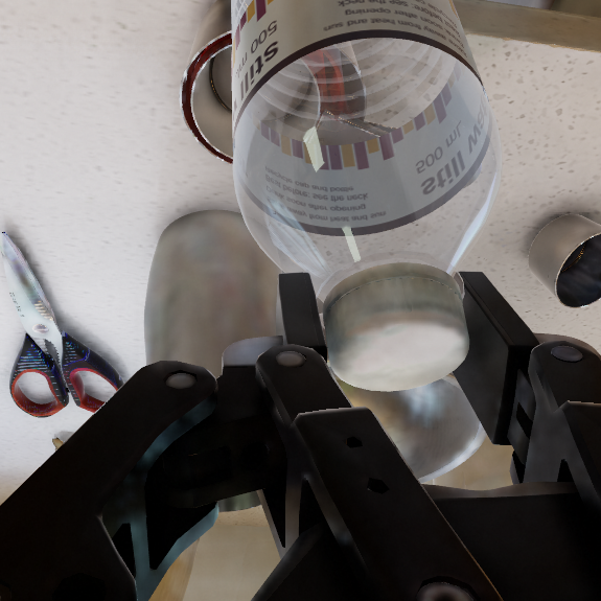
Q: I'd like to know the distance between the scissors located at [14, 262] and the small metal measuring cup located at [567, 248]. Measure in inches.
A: 13
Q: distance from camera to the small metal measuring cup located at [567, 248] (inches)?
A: 18
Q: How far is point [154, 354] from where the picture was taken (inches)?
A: 16
